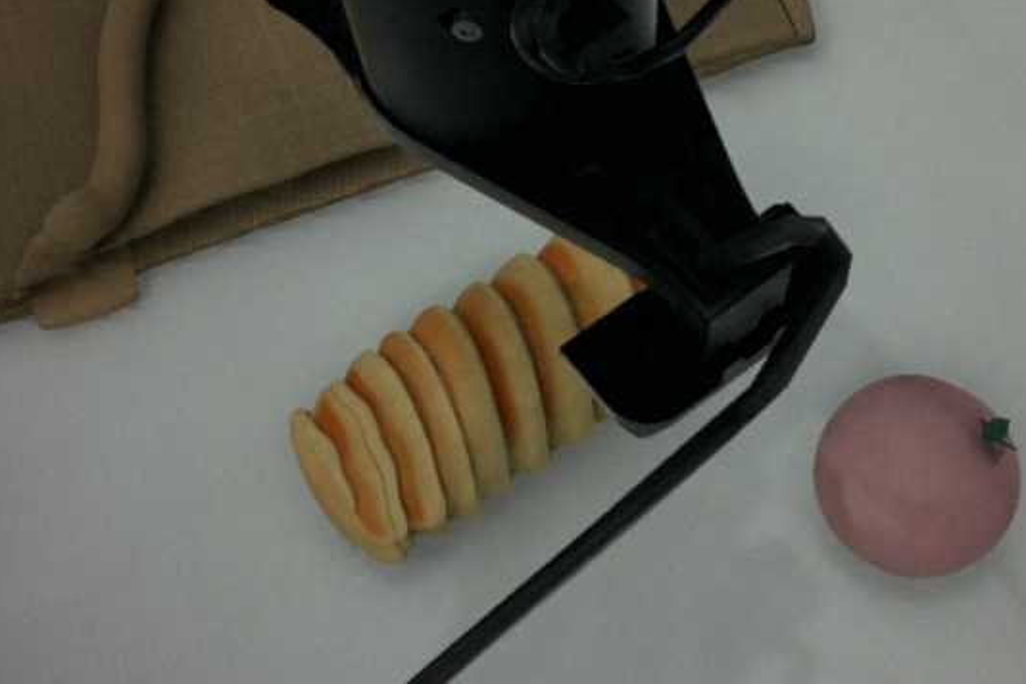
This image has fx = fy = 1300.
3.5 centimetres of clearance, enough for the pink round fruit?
no
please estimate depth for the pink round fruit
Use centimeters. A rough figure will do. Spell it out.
thirty-seven centimetres
